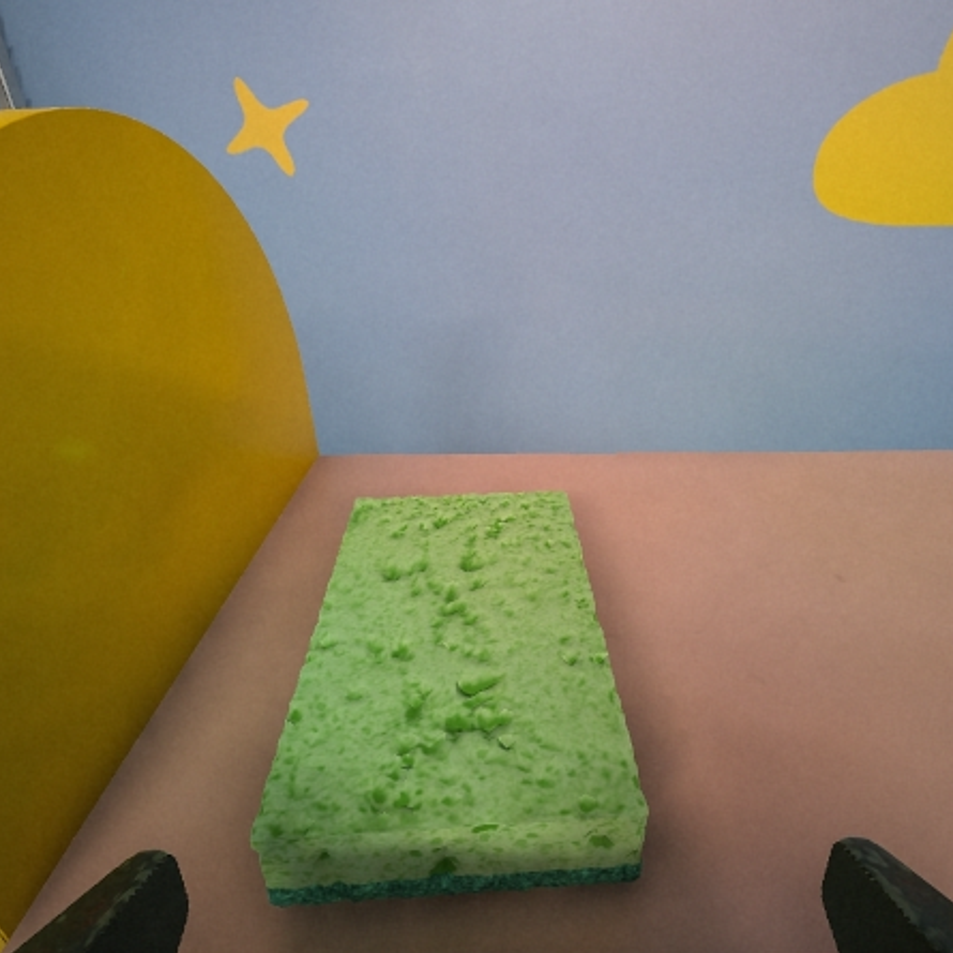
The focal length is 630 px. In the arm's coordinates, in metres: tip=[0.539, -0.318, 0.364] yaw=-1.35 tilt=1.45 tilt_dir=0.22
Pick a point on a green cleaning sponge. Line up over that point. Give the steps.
Green cleaning sponge: pixel (519, 722)
Going straight down, the gripper lands: below the picture
Gap right in the picture ≈ 0.003 m
Gap up in the picture ≈ 0.037 m
Picture right, in the arm's axes = (cos(yaw), sin(yaw)) = (cos(-1.35), sin(-1.35)) = (0.219, -0.976)
Picture up, in the arm's axes = (-sin(yaw), cos(yaw)) = (0.976, 0.219)
Move = gap right × picture right + gap up × picture up = 0.003 × (0.219, -0.976) + 0.037 × (0.976, 0.219) = (0.037, 0.005) m
New position = tip + move = (0.539, -0.318) + (0.037, 0.005) = (0.576, -0.313) m
Length of the move = √(0.037² + 0.005²) = 0.037 m
Lined up to begin with (within 0.02 m)? 0.037 ≥ 0.02, so no
